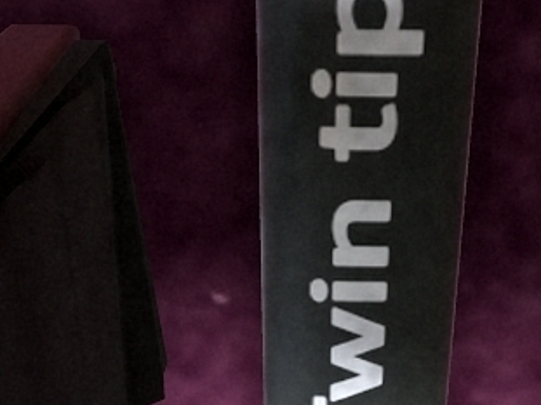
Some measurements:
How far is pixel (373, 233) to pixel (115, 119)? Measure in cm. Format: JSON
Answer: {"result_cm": 2.1}
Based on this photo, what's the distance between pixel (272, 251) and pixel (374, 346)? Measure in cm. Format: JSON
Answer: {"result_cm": 1.1}
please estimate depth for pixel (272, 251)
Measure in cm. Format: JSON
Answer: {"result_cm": 7.5}
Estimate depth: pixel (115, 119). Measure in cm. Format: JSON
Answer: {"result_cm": 6.2}
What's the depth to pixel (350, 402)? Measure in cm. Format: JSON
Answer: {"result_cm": 7.9}
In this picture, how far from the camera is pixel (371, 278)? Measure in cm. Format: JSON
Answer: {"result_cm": 7.3}
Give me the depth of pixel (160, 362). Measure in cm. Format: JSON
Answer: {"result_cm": 7.1}
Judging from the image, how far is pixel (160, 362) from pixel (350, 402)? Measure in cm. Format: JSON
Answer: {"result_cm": 1.7}
